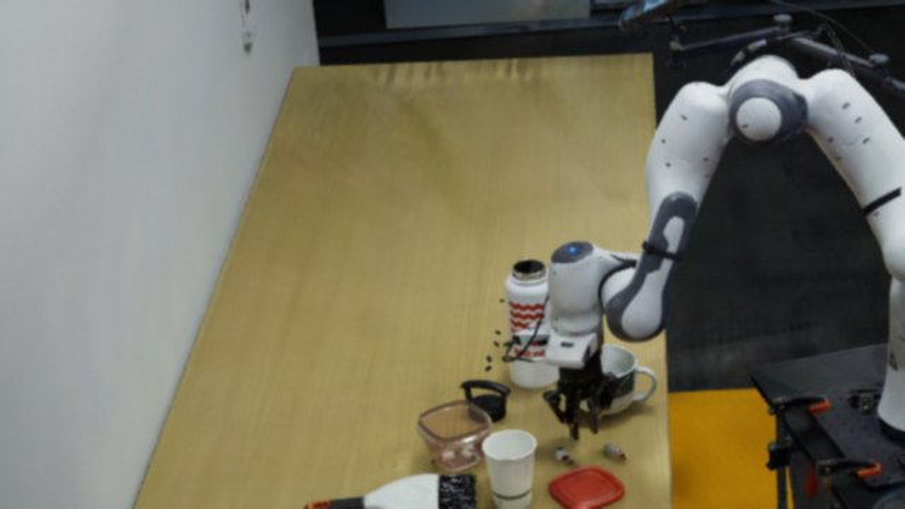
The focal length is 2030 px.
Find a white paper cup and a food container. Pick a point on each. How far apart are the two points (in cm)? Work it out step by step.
White paper cup: pixel (505, 467), depth ≈ 329.0 cm
Food container: pixel (448, 422), depth ≈ 351.7 cm
Offset across the image ≈ 10.7 cm
Depth offset = 351.7 - 329.0 = 22.7 cm
Straight-line distance = sqrt(offset across the image^2 + depth offset^2) = sqrt(10.7^2 + 22.7^2) = 25.1 cm
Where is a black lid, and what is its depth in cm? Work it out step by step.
Location: (489, 402)
Edges: (472, 380), (506, 409)
Apparent span = sqrt((506 - 472)^2 + (409 - 380)^2) = 45 px
Physical span ≈ 7.9 cm
Distance from the camera = focal length * physical span / apparent span = 2030 * 7.9 / 45 = 356.4 cm
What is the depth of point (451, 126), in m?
4.769
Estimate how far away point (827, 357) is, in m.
3.599
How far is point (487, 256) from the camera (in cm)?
416.1
